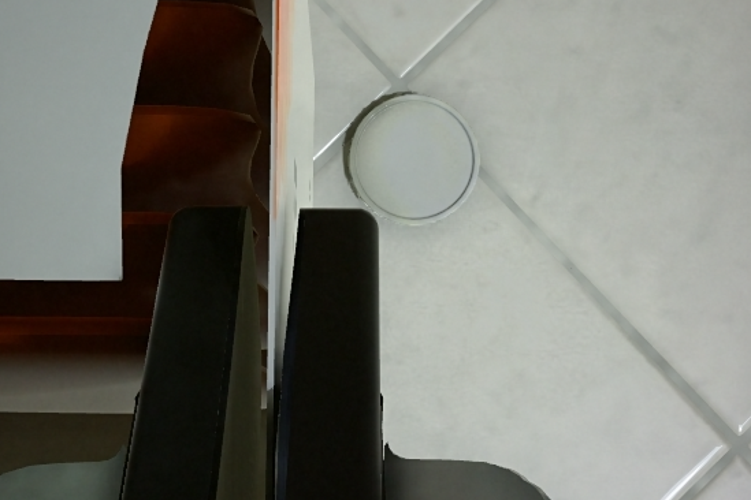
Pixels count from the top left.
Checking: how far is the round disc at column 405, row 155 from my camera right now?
Around 27.2 cm.
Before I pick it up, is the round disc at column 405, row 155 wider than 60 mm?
No
